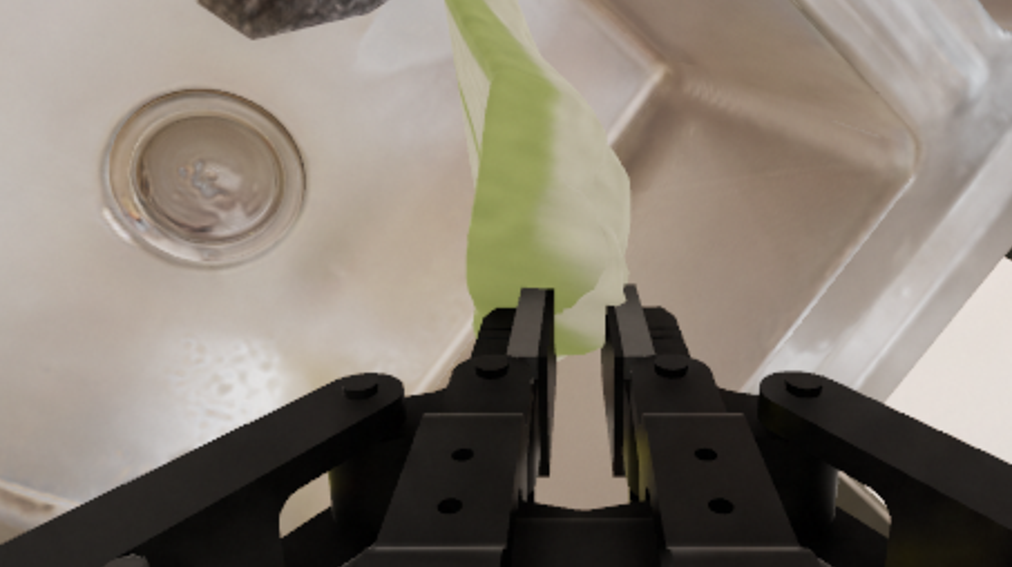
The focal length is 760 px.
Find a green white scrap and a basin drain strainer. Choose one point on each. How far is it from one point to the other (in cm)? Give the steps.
Green white scrap: pixel (535, 139), depth ~ 15.1 cm
Basin drain strainer: pixel (202, 164), depth ~ 48.9 cm
Gap in the image plane ~ 22.9 cm
Depth gap = 48.9 - 15.1 = 33.8 cm
Distance = sqrt(gap in the image plane**2 + depth gap**2) = sqrt(22.9**2 + 33.8**2) = 40.8 cm
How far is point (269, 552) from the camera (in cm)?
9.1
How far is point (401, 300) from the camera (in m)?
0.52
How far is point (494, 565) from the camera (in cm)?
6.3
